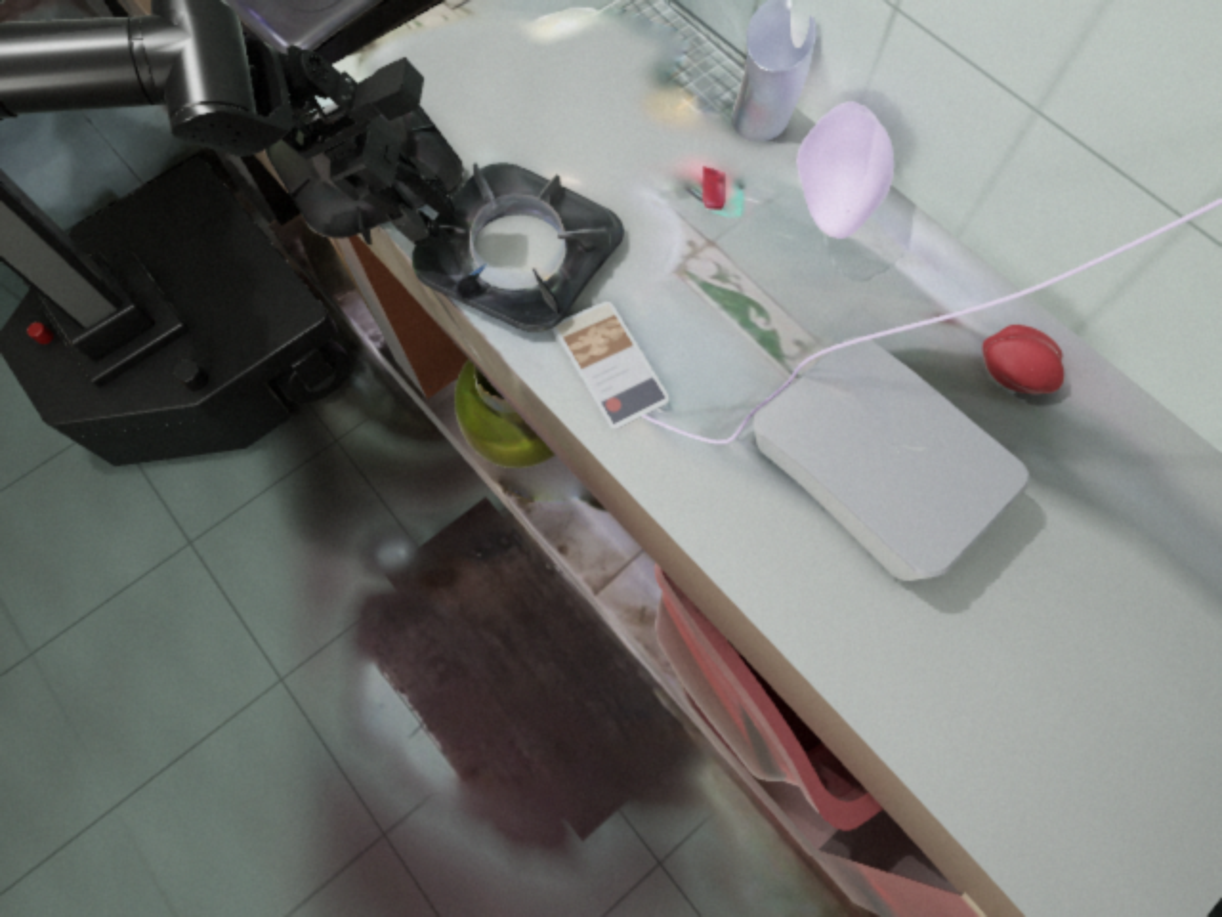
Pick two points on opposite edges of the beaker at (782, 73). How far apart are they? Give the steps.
Real size ≈ 8.2 cm
Edges: (744, 65), (805, 78)
Apparent size = √((805 − 744)² + (78 − 65)²) = 62 px
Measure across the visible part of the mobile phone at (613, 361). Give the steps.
Real size ≈ 8.6 cm
Edges: (582, 381), (639, 347)
Apparent size = √((639 − 582)² + (381 − 347)²) = 66 px
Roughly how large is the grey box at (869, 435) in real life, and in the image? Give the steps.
Real size ≈ 25.8 cm
Edges: (804, 374), (978, 538)
Apparent size = √((978 − 804)² + (538 − 374)²) = 239 px
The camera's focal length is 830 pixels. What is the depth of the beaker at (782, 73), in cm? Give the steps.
Depth = focal length × real size ÷ apparent size = 830 × 8.2 ÷ 62 = 109.8 cm
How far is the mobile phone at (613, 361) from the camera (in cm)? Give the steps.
Depth = focal length × real size ÷ apparent size = 830 × 8.6 ÷ 66 = 108.2 cm
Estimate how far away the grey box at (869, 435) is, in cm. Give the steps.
Depth = focal length × real size ÷ apparent size = 830 × 25.8 ÷ 239 = 89.6 cm
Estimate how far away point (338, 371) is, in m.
2.000
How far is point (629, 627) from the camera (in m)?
1.717
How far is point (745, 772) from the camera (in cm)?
165.0
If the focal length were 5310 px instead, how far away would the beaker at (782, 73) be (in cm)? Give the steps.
Depth = focal length × real size ÷ apparent size = 5310 × 8.2 ÷ 62 = 702.3 cm
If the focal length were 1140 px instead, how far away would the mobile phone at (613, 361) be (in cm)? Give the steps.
Depth = focal length × real size ÷ apparent size = 1140 × 8.6 ÷ 66 = 148.5 cm
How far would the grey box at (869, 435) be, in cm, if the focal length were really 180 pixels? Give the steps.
Depth = focal length × real size ÷ apparent size = 180 × 25.8 ÷ 239 = 19.4 cm
